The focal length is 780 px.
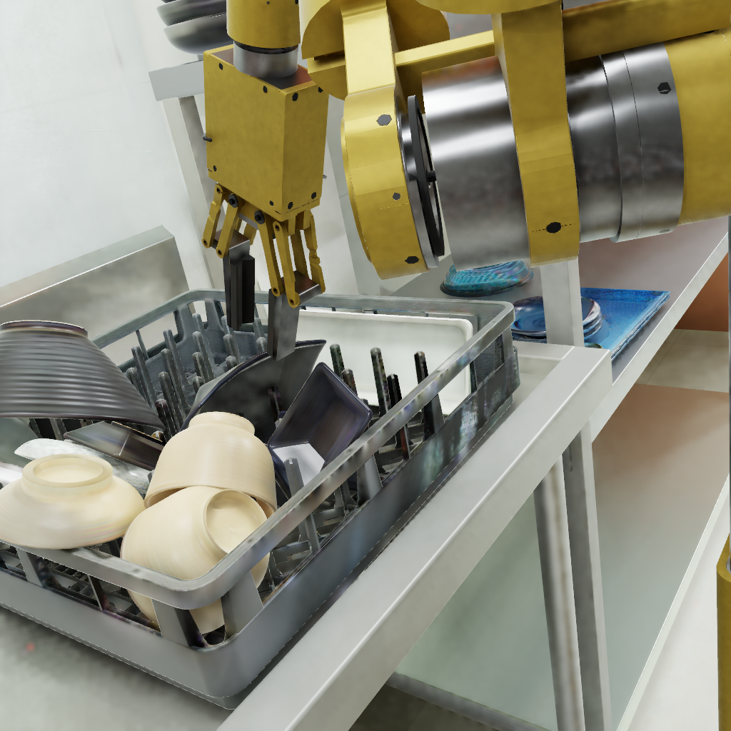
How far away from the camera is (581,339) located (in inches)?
36.93

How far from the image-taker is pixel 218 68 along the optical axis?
0.52 meters

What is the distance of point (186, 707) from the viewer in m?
0.53

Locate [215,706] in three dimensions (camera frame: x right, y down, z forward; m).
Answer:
(-0.101, 0.230, 0.528)

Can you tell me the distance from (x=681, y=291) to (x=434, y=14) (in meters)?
1.15

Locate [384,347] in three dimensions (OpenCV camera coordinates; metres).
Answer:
(0.020, -0.020, 0.843)

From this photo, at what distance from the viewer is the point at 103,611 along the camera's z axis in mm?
542

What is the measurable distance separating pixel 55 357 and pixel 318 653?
37.1 centimetres

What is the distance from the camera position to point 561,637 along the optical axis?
3.359ft

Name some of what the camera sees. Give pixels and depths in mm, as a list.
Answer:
- dark grey dishwasher rack [61,598]: 570 mm
- cream round dish [64,484]: 543 mm

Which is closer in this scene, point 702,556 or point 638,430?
point 702,556

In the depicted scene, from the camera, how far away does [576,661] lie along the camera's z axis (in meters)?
1.05

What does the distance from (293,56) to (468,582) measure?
1.27 metres

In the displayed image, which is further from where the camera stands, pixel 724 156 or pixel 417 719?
pixel 417 719

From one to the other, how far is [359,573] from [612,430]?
1508 millimetres

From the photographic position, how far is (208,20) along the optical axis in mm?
998

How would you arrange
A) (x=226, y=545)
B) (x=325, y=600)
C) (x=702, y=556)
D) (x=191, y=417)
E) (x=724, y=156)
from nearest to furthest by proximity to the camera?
(x=724, y=156)
(x=226, y=545)
(x=325, y=600)
(x=191, y=417)
(x=702, y=556)

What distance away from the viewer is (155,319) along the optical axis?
1.02 m
